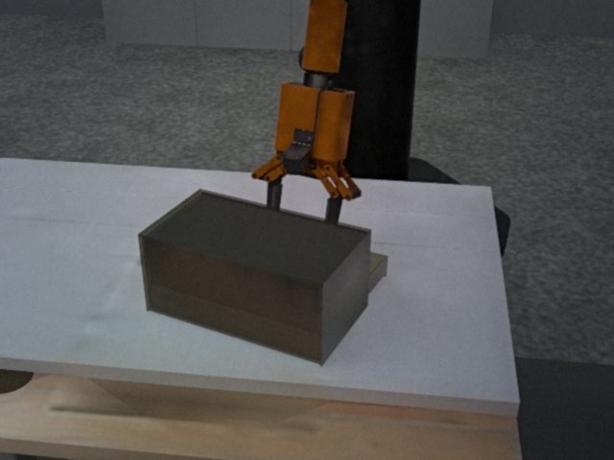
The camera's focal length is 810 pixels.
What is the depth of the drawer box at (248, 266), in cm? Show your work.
Physical size ≈ 27.3 cm
Opposite edges: (140, 232), (368, 305)
Size in pixels = √((368 - 140)² + (305 - 232)²) = 239 px
Distance from the camera = focal length × physical size / size in pixels = 810 × 27.3 / 239 = 92.5 cm
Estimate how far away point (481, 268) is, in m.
1.041
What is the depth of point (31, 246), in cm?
108.7
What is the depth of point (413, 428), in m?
0.815
